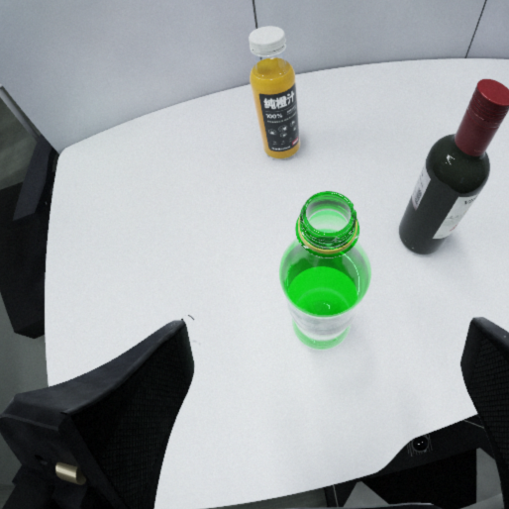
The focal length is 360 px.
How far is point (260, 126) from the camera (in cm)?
42.6
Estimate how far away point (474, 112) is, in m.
0.224
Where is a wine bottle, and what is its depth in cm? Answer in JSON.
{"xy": [448, 182], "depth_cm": 28.5}
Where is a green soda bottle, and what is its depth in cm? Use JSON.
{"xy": [333, 290], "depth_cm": 21.2}
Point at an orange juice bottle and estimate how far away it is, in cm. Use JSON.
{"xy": [281, 120], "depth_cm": 40.4}
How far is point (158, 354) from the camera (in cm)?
9.9
